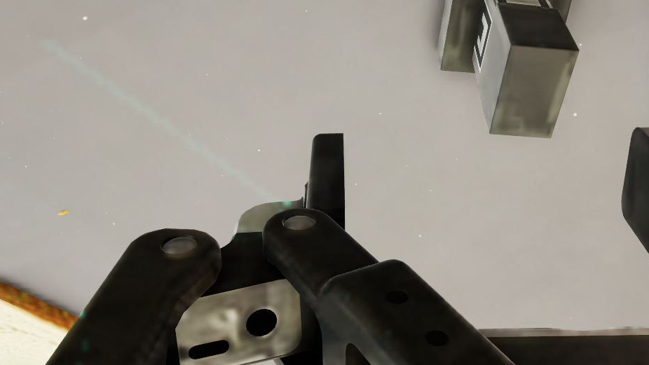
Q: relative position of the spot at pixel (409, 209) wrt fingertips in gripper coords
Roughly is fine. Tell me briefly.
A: 0 in left, 4 in down and 6 in forward, gripper frame.
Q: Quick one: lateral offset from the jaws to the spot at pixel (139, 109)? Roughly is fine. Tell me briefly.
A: Roughly 4 in left for the spot at pixel (139, 109).
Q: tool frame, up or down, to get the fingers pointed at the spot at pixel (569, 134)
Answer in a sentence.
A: For pointing at the spot at pixel (569, 134), the required vertical shift in the end effector's frame is down.
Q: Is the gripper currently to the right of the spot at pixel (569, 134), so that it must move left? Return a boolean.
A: false
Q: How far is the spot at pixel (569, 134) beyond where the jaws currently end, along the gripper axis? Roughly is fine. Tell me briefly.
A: Approx. 5 in.
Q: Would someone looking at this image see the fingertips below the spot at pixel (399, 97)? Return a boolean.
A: True.
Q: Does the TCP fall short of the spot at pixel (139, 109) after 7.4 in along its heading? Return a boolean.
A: false
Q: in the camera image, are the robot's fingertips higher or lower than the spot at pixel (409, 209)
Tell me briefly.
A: The robot's fingertips are higher in the camera image.
